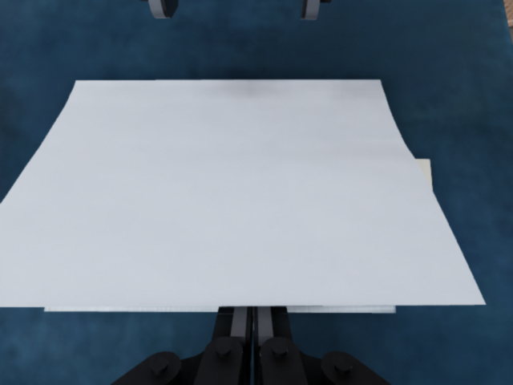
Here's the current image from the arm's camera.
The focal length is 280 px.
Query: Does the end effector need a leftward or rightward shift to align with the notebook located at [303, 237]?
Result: Right
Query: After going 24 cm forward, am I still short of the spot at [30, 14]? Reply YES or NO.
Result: NO
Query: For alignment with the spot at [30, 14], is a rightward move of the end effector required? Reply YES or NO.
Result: NO
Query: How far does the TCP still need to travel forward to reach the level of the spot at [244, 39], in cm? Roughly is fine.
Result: 14 cm
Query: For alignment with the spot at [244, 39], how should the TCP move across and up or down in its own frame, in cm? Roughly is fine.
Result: Left 1 cm and up 14 cm
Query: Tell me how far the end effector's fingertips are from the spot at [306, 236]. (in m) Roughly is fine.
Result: 0.04 m
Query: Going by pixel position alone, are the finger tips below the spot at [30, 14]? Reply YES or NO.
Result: YES
